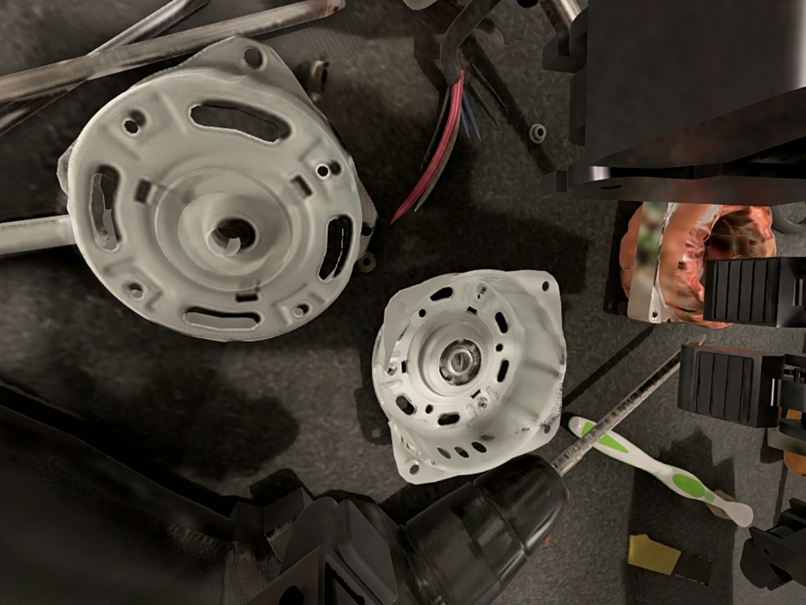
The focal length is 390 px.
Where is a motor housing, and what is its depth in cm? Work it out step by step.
Location: (446, 378)
Edges: (374, 387), (565, 360)
Apparent size = sqrt((565 - 374)**2 + (387 - 360)**2) = 193 px
Physical size ~ 8.4 cm
Depth = focal length * physical size / apparent size = 390 * 8.4 / 193 = 17.0 cm
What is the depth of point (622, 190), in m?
0.063
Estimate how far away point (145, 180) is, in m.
0.099
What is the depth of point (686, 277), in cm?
18.3
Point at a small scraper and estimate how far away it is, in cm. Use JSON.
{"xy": [639, 547], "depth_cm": 25.5}
